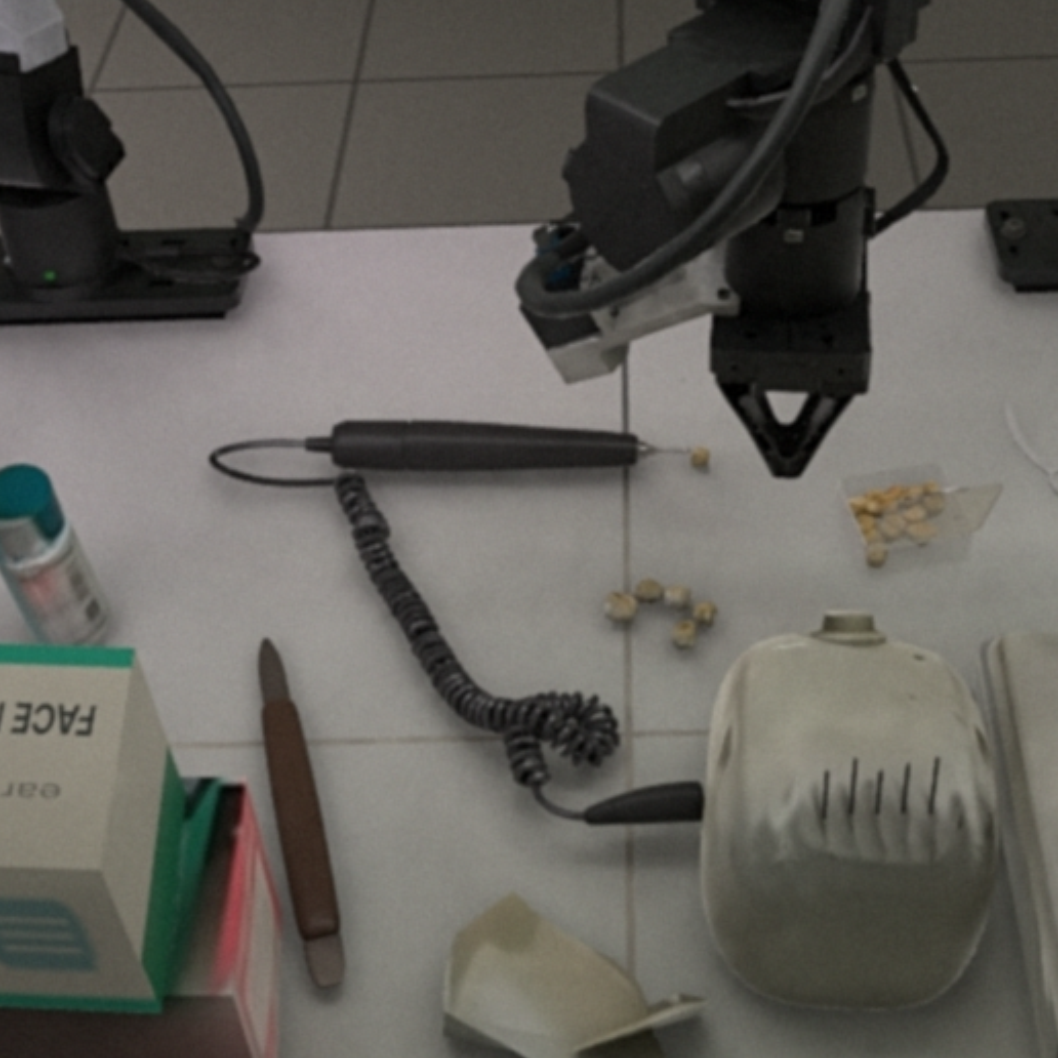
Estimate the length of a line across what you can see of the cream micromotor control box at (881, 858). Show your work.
True span ≈ 13.7 cm
Edges: (718, 693), (973, 951)
Span in the image = √((973 - 718)² + (951 - 693)²) = 363 px
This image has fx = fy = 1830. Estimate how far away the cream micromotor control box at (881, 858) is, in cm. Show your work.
Depth = focal length × true span / span in the image = 1830 × 13.7 / 363 = 69.1 cm
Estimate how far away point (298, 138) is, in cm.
263.9
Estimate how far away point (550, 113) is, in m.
2.662
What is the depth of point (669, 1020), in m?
0.679
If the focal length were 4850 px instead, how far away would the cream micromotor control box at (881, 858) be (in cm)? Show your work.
Depth = focal length × true span / span in the image = 4850 × 13.7 / 363 = 183.0 cm
